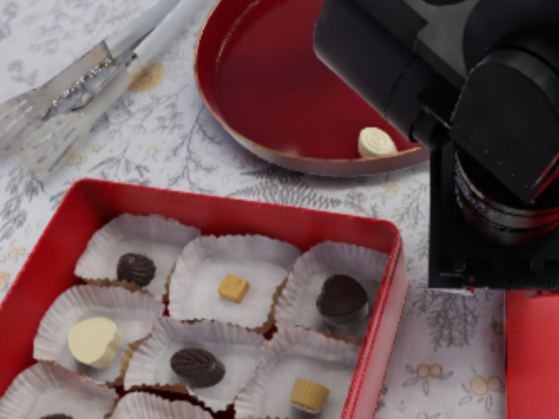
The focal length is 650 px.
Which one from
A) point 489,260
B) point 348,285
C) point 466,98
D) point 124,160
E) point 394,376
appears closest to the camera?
point 466,98

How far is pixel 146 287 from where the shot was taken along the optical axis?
1.641 ft

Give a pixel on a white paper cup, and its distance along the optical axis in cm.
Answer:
(126, 315), 48.9 cm

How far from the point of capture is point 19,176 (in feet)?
2.006

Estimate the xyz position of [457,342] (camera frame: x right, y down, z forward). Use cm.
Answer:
(11.8, 8.8, 41.3)

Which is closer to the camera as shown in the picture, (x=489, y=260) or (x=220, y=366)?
(x=489, y=260)

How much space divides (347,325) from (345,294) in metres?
0.023

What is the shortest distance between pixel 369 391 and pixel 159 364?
0.523 ft

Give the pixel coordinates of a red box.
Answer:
(9, 327)

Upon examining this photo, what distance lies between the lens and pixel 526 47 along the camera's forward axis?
16.2cm

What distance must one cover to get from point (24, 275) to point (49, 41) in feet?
1.141

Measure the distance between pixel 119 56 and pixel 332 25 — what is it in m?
0.462

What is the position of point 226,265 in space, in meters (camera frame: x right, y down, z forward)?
(-0.039, 0.043, 0.494)

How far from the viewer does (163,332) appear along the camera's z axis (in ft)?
1.503

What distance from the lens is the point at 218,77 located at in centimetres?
62.3

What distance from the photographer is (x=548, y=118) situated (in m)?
0.161

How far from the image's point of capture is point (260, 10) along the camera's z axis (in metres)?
0.669

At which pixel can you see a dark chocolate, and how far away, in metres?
[340, 294], 0.435 metres

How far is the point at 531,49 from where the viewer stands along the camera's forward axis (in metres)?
0.161
